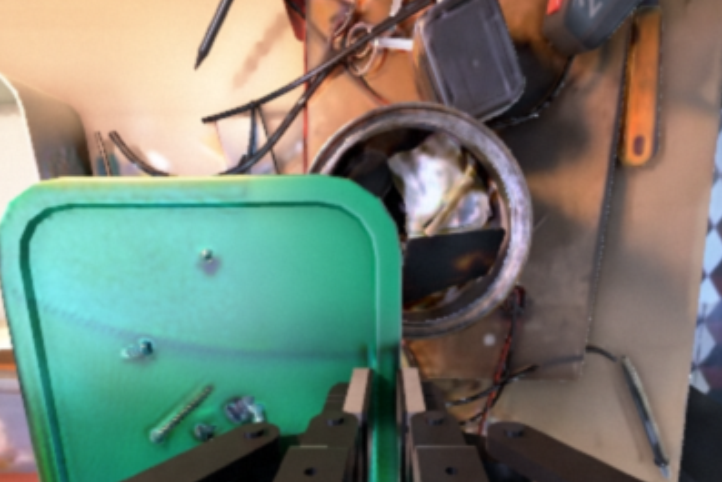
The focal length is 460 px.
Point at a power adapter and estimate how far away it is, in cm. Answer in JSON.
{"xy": [459, 40], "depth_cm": 23.0}
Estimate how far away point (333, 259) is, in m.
0.150
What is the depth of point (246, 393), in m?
0.161
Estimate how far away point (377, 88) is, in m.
0.292
